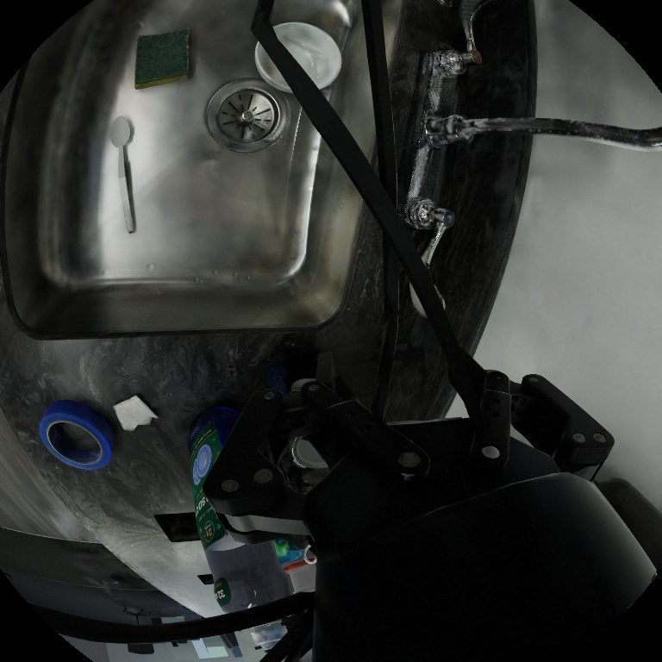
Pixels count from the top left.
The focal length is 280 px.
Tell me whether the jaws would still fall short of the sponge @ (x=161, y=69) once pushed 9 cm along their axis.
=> yes
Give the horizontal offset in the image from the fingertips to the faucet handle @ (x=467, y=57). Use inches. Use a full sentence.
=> The side offset from the fingertips to the faucet handle @ (x=467, y=57) works out to 4.2 in right.
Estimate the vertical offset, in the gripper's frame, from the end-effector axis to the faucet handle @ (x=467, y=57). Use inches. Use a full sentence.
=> In the gripper frame, the vertical correction needed to align with the faucet handle @ (x=467, y=57) is 11.5 in up.
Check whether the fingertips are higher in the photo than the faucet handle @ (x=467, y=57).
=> No.
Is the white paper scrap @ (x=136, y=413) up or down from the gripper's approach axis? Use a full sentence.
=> To aim directly at the white paper scrap @ (x=136, y=413), the end effector must shift, in its own frame, down.
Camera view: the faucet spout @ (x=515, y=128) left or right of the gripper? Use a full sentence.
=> Relative to my fingers, the faucet spout @ (x=515, y=128) is on my right.
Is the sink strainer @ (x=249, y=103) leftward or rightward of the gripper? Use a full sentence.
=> Compared with the jaws, the sink strainer @ (x=249, y=103) is off to the left.
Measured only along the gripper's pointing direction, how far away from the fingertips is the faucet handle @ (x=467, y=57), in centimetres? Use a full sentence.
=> The along-axis distance from the fingertips to the faucet handle @ (x=467, y=57) works out to 10.6 cm.
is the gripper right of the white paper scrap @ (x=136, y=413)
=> yes
